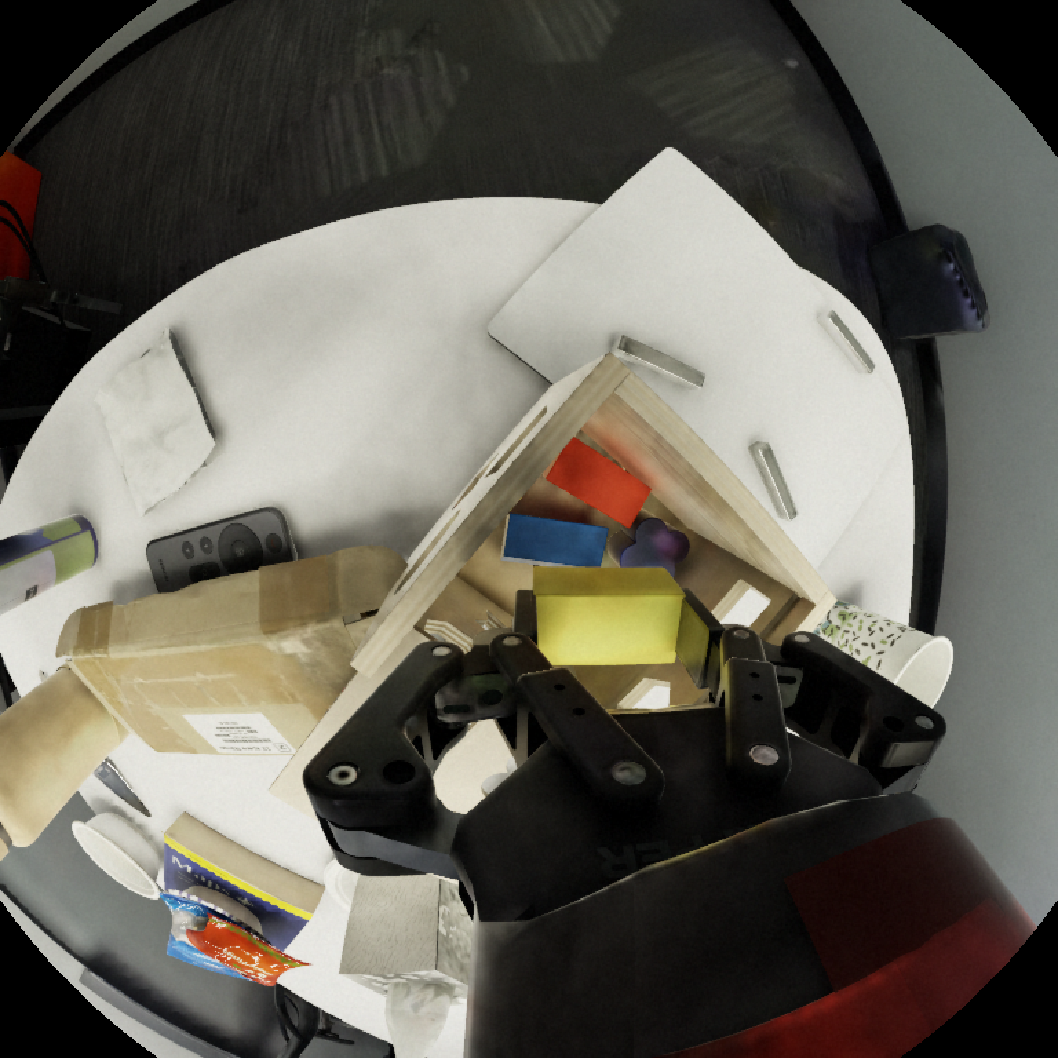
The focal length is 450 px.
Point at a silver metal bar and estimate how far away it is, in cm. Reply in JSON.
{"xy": [832, 320], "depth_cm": 24.5}
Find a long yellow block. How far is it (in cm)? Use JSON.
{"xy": [594, 604], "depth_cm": 15.1}
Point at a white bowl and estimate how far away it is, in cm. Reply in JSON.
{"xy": [137, 839], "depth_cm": 31.7}
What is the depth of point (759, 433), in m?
0.28
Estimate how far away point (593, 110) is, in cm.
82.5
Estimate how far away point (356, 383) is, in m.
0.26
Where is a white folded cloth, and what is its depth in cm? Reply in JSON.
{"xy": [181, 441], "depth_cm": 23.9}
